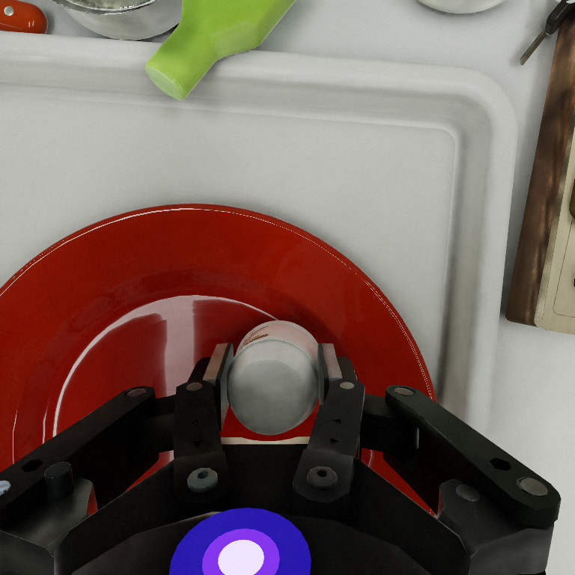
Hand cam up/down from the tool axis for the metal container @ (117, 22) ... up
sideways offset of the metal container @ (117, 22) from fingertips ... left by 8cm
distance camera to the metal container @ (117, 22) ... 22cm
